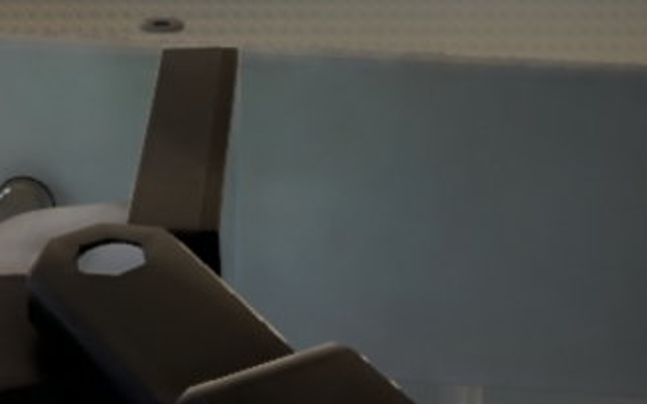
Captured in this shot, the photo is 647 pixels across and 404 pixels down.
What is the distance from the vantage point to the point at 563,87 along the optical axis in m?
0.228

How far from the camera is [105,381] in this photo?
0.108 meters

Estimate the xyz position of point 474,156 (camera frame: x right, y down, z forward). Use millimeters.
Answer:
(20, -6, 233)

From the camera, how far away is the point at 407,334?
0.243 m

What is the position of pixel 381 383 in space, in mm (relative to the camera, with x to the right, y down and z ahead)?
(3, 10, 99)

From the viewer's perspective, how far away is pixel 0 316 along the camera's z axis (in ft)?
0.400

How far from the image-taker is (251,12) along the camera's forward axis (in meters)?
0.248

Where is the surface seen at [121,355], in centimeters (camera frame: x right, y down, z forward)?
(-1.3, 1.0, 10.7)

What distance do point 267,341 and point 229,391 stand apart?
12 millimetres

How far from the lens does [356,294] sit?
242mm

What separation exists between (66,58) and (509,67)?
0.198 feet

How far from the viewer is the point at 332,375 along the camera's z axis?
0.099 m

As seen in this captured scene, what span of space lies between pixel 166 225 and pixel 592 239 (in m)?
0.118

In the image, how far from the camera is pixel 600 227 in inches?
9.23

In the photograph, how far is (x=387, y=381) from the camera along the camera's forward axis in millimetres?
99

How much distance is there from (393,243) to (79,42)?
0.169 ft
